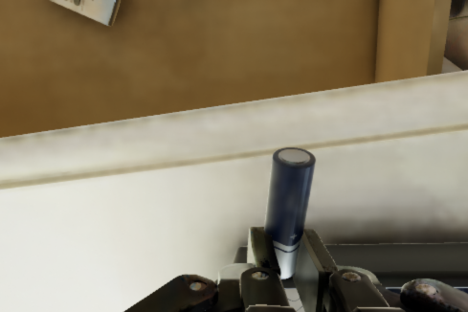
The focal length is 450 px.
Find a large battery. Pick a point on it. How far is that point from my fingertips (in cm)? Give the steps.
Where the fingertips would meet: at (279, 251), depth ≈ 17.4 cm
Large battery: at (290, 223), depth ≈ 15.4 cm
Forward = object depth − fingertip depth = 15.4 − 17.4 = -2.0 cm
Right of the fingertips ≈ 0.0 cm
Down from the fingertips ≈ -1.2 cm
Total distance = √(forward² + right² + down²) = √((-2.0)² + 0.0² + (-1.2)²) = 2.3 cm
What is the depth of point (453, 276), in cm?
21.0
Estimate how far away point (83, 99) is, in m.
0.405
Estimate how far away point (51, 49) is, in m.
0.381
